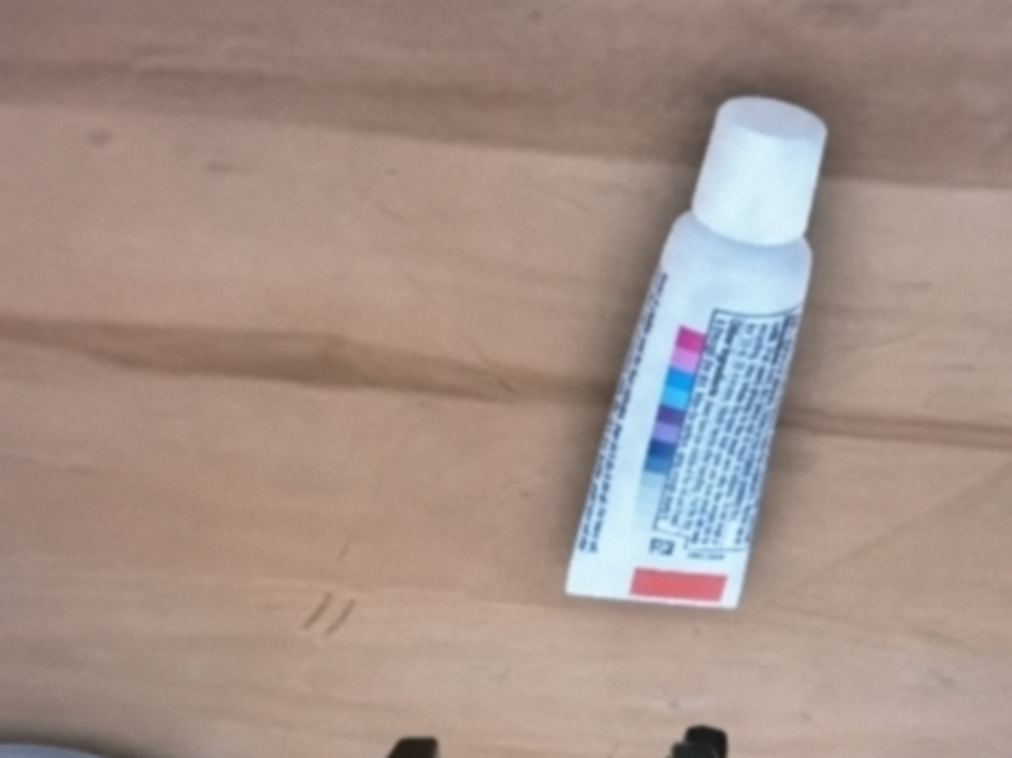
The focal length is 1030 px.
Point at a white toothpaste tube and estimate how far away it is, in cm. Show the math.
Position in the image: (691, 479)
Edge pixels: (615, 397), (771, 435)
Size in the image = √((771 - 615)² + (435 - 397)²) = 161 px
Physical size ≈ 2.7 cm
Distance = focal length · physical size / size in the image = 1030 · 2.7 / 161 = 17.3 cm
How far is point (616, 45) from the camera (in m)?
0.152
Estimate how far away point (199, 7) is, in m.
0.153
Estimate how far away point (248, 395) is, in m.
0.189
